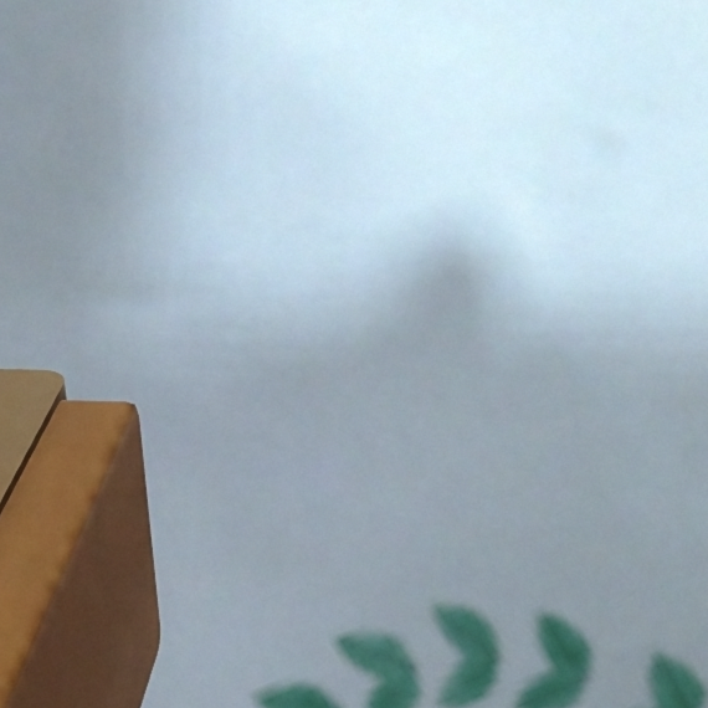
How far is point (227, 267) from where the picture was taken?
0.162 m

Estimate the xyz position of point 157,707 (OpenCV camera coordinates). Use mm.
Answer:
(-21, 37, 164)

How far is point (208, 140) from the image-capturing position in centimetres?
16.2

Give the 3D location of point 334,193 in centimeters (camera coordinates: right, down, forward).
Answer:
(-0.2, -1.6, 16.1)

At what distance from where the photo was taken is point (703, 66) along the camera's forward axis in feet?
0.514

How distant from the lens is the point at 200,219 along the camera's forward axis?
0.162 metres

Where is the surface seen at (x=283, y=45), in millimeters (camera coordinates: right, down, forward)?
(-7, -30, 160)

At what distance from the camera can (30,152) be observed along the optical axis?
164mm

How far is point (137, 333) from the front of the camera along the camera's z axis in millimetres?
164

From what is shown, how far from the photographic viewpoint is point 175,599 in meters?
0.164

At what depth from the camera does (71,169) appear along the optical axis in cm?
16.4

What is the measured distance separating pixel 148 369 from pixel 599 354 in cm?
4.6

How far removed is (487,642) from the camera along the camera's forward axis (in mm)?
159

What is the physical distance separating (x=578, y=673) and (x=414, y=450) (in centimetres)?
2.8
